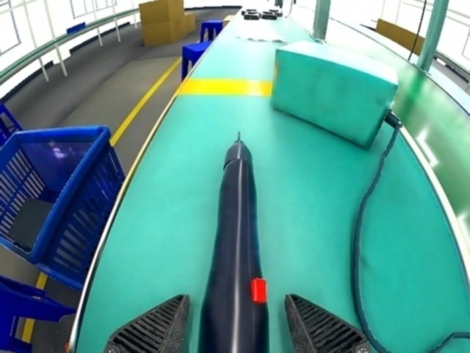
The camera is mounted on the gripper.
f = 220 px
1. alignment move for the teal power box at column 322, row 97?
right 10.4 centimetres, up 12.9 centimetres
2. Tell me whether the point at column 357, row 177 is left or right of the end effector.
right
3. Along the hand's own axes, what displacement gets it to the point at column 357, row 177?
right 13.2 centimetres, up 4.3 centimetres, forward 10.9 centimetres
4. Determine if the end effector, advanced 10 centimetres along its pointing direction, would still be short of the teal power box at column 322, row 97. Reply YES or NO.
YES
